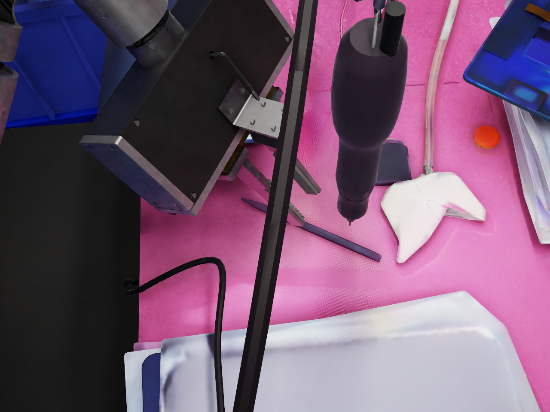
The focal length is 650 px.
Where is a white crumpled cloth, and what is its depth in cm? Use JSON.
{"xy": [447, 197], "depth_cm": 57.4}
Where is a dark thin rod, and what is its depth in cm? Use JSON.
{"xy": [324, 232], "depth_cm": 57.4}
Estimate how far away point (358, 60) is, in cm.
33.7
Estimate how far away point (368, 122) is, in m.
0.374
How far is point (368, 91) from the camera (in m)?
0.349
